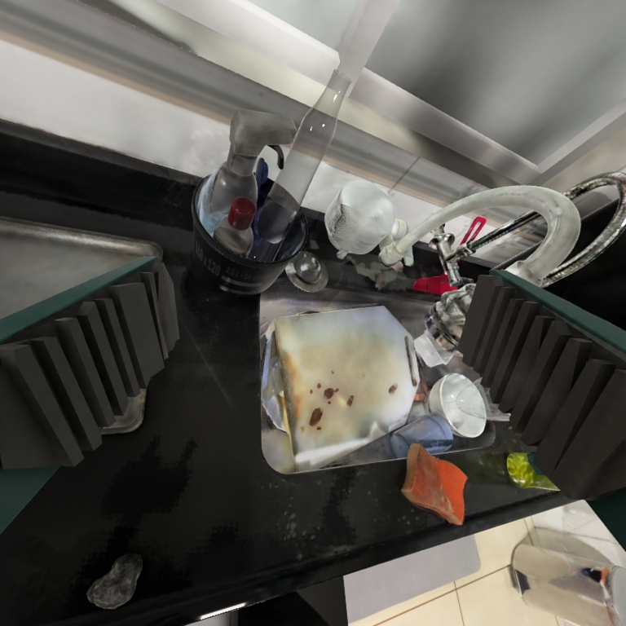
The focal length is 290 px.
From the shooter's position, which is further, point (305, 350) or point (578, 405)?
point (305, 350)

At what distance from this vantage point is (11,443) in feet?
0.13

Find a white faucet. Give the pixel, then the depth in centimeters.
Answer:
[561,232], 21.4 centimeters

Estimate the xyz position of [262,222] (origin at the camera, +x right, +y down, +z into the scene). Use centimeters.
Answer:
(-7.6, -13.8, 44.2)

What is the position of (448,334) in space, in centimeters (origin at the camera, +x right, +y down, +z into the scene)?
(12.2, 1.9, 26.2)

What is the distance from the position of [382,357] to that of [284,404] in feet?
0.82

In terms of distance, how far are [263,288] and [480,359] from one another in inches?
17.41

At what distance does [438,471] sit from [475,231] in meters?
0.50

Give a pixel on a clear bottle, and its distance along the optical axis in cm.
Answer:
(282, 215), 43.2 cm

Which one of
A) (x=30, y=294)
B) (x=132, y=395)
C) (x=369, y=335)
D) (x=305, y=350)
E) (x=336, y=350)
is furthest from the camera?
(x=369, y=335)

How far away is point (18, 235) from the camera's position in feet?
1.24

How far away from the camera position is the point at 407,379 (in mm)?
685

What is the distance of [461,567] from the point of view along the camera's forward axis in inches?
55.18

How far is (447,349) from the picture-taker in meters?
0.27

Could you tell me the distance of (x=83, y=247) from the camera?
40.9cm

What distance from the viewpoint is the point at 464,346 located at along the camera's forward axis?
80mm

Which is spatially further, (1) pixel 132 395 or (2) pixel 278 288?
(2) pixel 278 288

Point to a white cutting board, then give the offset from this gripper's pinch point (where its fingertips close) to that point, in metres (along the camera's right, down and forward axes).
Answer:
(358, 364), offset (0.092, 0.109, 0.525)

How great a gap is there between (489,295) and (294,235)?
44.1 centimetres

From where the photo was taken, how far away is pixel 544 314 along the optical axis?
0.177ft
